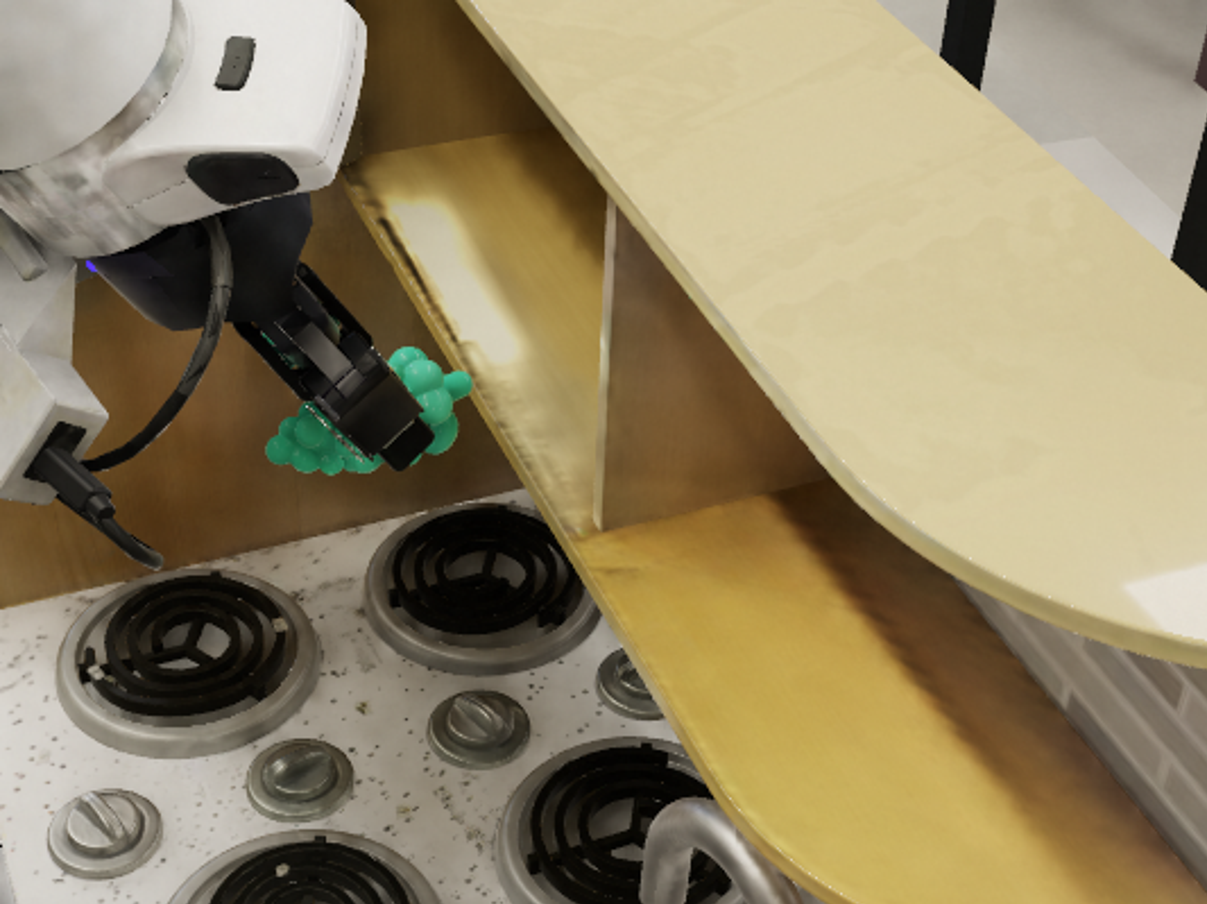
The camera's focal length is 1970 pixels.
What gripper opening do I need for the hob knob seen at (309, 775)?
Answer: ~1.3 in
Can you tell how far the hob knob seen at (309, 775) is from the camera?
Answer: ~38.5 in
